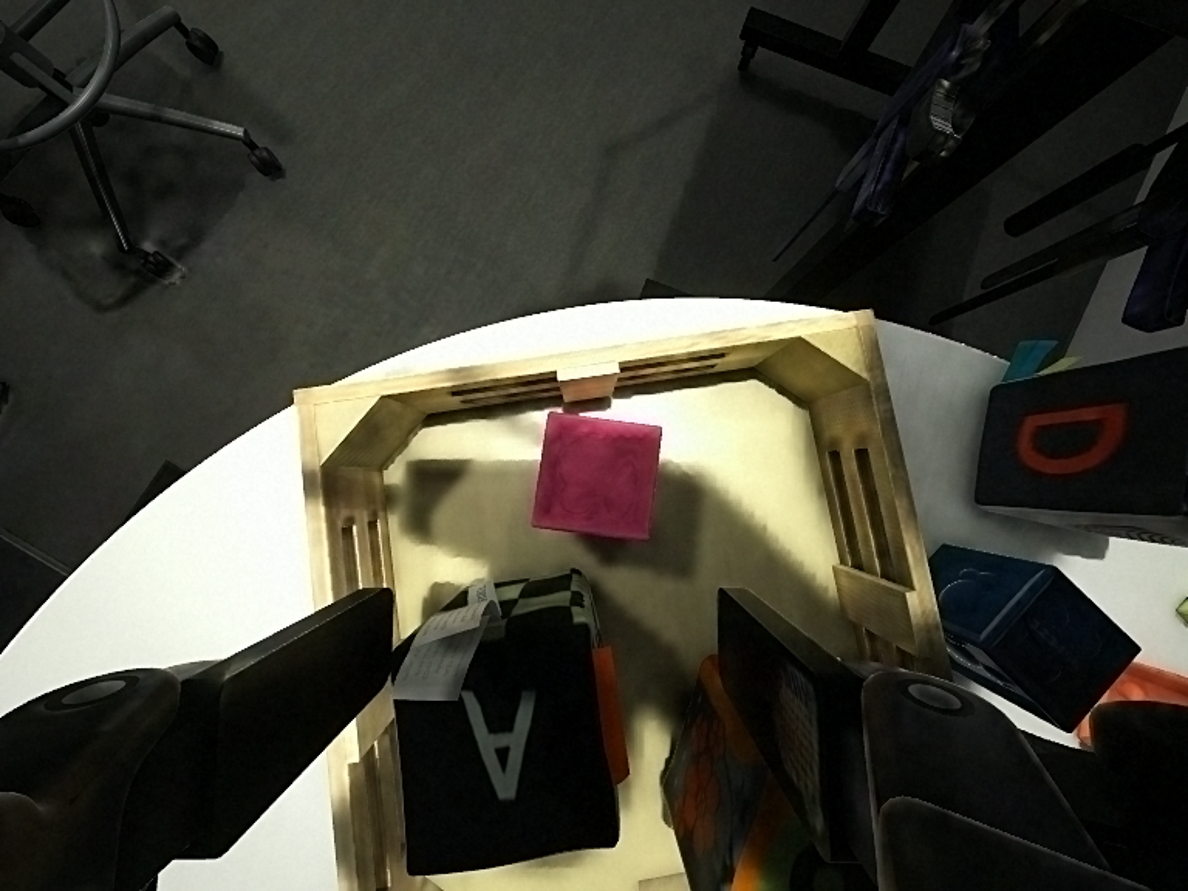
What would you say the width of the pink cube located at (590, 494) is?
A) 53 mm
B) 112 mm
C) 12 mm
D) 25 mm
A
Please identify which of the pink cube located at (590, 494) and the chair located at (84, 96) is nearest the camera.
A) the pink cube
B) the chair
A
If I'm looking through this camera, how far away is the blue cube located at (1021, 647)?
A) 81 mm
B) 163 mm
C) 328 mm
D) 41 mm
B
